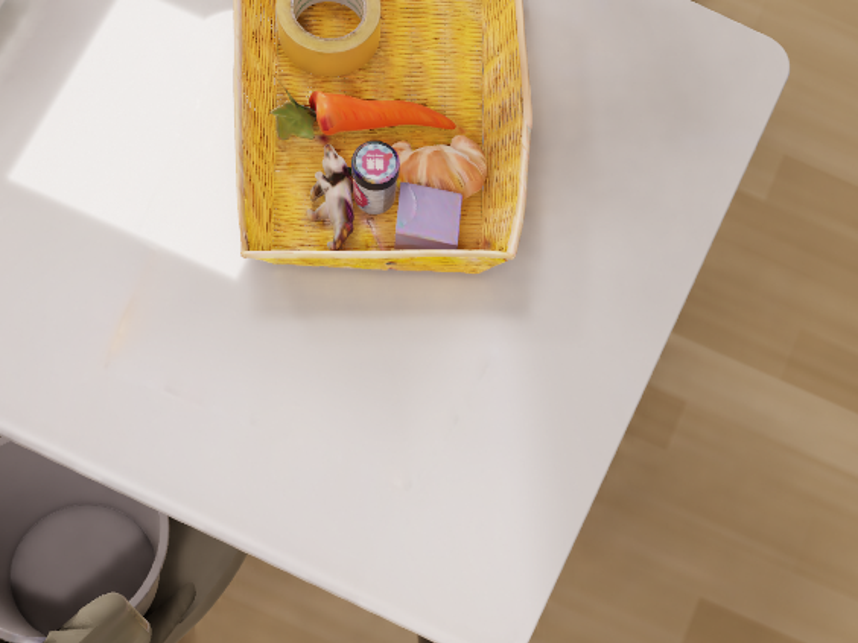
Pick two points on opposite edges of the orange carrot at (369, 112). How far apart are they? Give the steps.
True size ~ 18.0 cm
Opposite edges: (269, 112), (439, 112)
Size in pixels = 439 - 269 = 170 px
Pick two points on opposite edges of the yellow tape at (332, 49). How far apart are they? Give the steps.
True size ~ 10.8 cm
Opposite edges: (278, 38), (379, 38)
Size in pixels = 379 - 278 = 101 px
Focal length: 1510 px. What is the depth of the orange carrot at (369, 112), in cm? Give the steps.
Depth = focal length * true size / size in pixels = 1510 * 18.0 / 170 = 159.9 cm
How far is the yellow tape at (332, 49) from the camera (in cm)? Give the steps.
Depth = focal length * true size / size in pixels = 1510 * 10.8 / 101 = 161.5 cm
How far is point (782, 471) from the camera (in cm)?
238.4
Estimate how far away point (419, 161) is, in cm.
158.7
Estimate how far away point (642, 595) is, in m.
2.297
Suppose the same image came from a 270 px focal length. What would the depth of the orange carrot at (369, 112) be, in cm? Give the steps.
Depth = focal length * true size / size in pixels = 270 * 18.0 / 170 = 28.6 cm
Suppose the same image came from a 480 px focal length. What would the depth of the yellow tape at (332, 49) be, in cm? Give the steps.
Depth = focal length * true size / size in pixels = 480 * 10.8 / 101 = 51.3 cm
